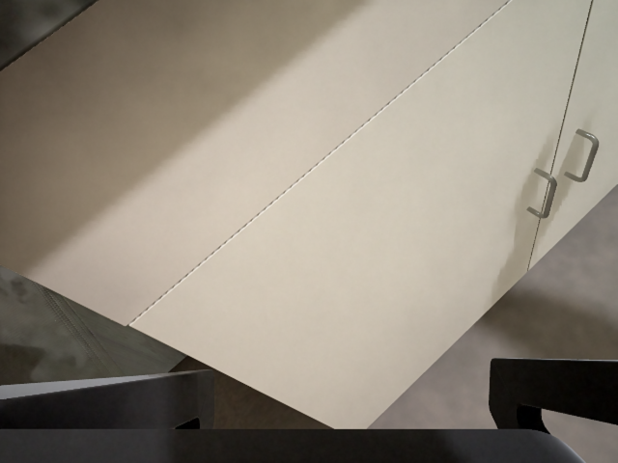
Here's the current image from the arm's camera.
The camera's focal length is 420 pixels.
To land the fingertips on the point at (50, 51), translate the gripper 12 centimetres to the left, 11 centimetres up and 8 centimetres forward.
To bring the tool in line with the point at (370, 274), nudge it right.
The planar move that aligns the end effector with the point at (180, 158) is 9 centimetres to the left and 7 centimetres up.
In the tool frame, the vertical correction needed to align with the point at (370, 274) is 4 centimetres down.
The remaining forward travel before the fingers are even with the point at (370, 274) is 37 centimetres.
